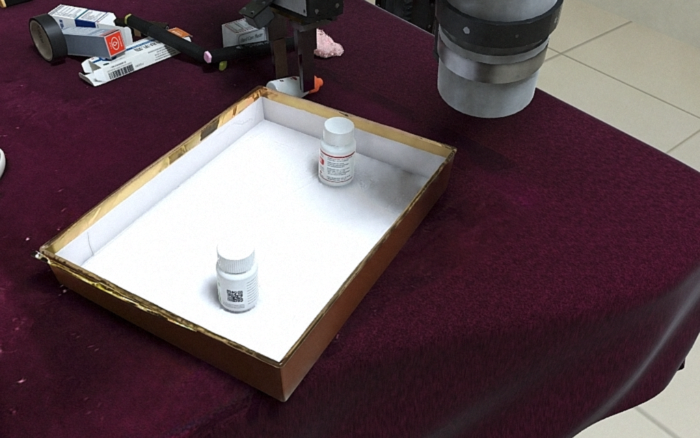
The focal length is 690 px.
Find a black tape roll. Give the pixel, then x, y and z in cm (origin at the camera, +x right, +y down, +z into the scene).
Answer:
(51, 53), at (-36.2, -20.1, 83.5)

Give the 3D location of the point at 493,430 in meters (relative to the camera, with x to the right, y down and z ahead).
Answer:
(0.144, 0.211, 0.687)

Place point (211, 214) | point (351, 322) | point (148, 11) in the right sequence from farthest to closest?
point (148, 11), point (211, 214), point (351, 322)

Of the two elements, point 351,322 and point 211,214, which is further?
point 211,214

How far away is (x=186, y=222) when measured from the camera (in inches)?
25.23

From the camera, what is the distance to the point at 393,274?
23.91 inches

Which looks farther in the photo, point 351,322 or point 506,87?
point 351,322

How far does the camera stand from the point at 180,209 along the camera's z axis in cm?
65.4

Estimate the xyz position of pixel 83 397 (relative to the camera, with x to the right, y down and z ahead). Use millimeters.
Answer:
(-191, 128, 493)

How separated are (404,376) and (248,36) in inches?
19.84

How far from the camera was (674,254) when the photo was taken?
64.8 centimetres

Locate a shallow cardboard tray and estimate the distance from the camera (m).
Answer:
[260, 186], 0.688 m

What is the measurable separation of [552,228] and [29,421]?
47.8 centimetres

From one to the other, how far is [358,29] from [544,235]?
0.461m

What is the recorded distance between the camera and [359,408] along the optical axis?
592 mm

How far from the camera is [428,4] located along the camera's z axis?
1.206 meters

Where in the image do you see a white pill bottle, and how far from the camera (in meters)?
(236, 298), 0.548 meters

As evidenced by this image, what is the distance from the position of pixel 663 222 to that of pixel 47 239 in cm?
58.6

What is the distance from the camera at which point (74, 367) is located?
0.512m

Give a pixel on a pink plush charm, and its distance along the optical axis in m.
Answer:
(327,45), 0.892 m

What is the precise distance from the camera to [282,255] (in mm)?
616
